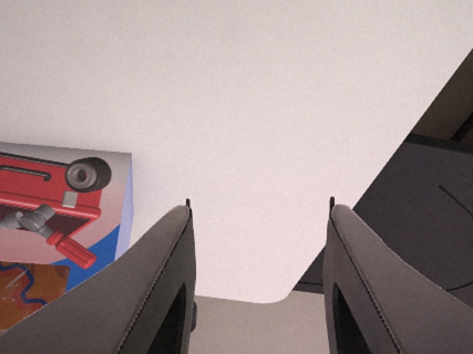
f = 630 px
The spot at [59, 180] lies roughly 299 mm from the fingertips.
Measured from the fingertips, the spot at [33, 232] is 282 mm away.
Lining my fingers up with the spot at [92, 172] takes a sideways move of 109 mm to the left.
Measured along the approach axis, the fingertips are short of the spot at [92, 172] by 238 mm.
